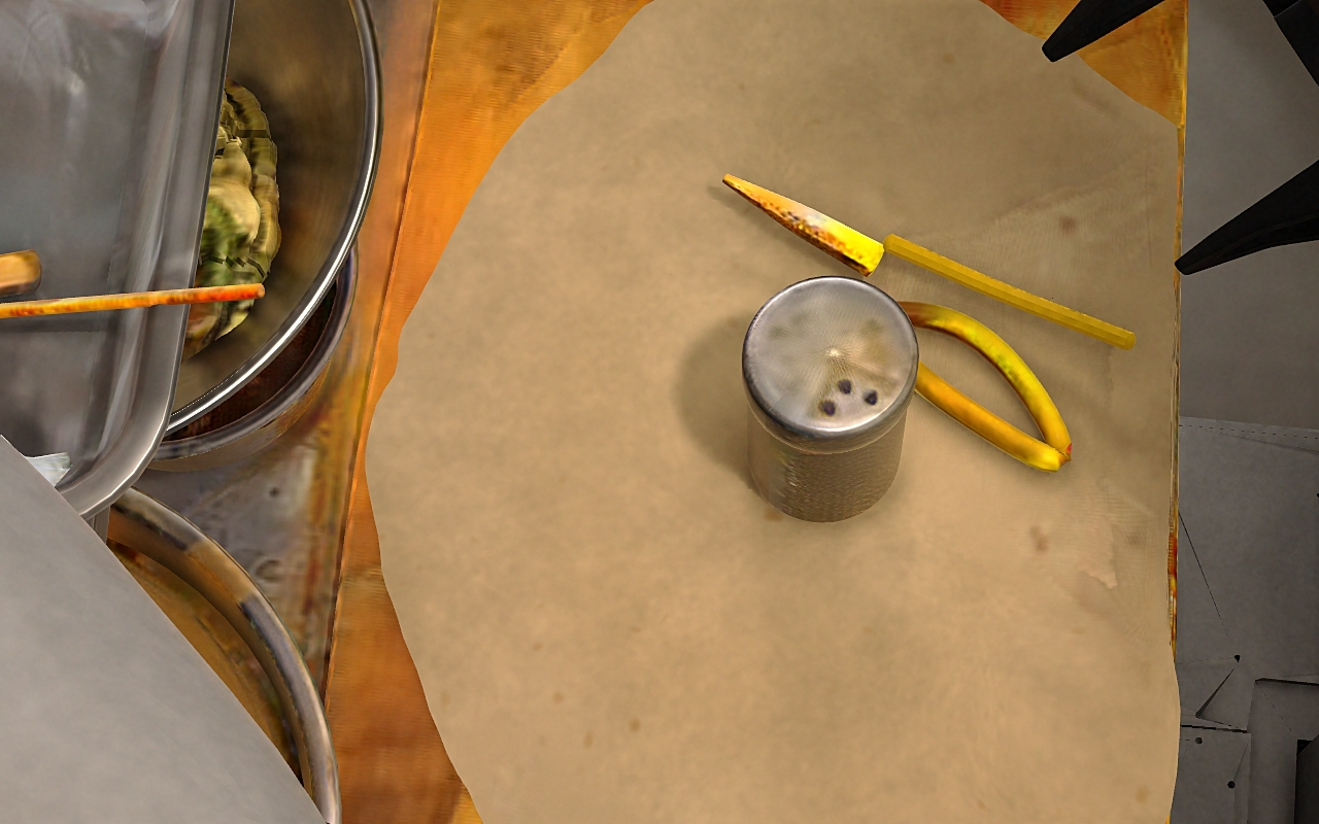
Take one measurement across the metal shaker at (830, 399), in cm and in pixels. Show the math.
Actual span ≈ 6.1 cm
Edges: (746, 399), (910, 399)
Span in the image = 910 − 746 = 164 px
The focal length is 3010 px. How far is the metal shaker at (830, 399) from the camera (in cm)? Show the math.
Distance from the camera = focal length × actual span / span in the image = 3010 × 6.1 / 164 = 112.0 cm
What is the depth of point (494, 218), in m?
1.253
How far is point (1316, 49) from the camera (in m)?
1.022
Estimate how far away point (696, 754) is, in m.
1.182
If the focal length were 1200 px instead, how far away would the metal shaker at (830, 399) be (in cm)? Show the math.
Distance from the camera = focal length × actual span / span in the image = 1200 × 6.1 / 164 = 44.6 cm
